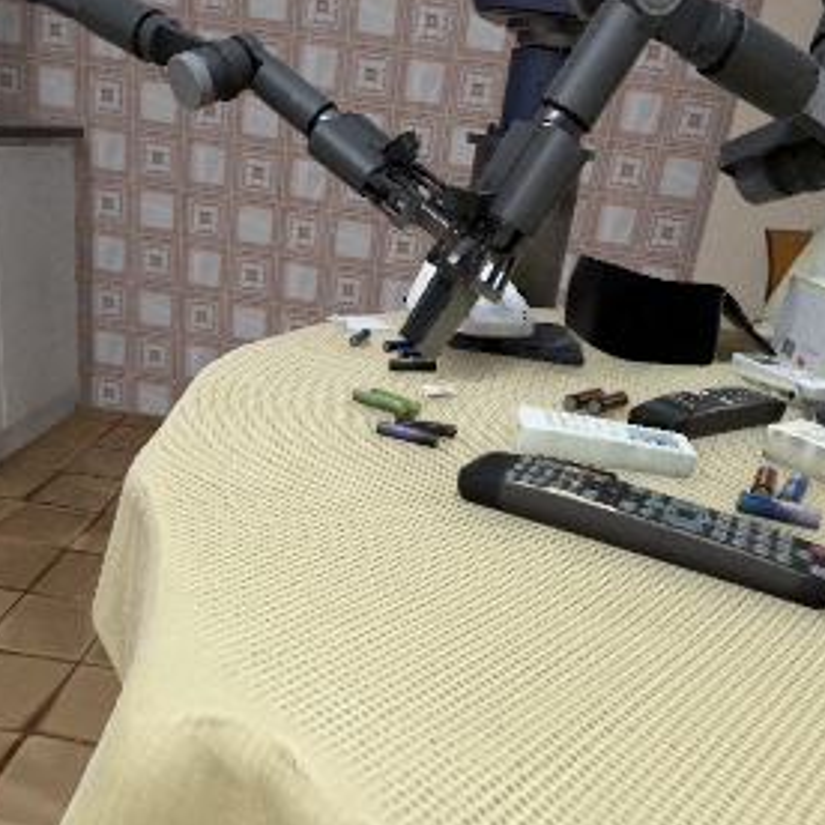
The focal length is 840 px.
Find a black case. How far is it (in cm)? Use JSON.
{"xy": [680, 330], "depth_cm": 87.2}
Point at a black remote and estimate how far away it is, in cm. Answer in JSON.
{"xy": [721, 405], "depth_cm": 67.6}
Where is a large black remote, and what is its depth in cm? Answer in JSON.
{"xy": [659, 536], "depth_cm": 44.7}
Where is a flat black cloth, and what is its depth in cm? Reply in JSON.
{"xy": [554, 339], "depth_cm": 86.9}
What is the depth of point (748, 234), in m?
2.339
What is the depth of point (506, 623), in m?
0.381
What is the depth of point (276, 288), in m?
2.623
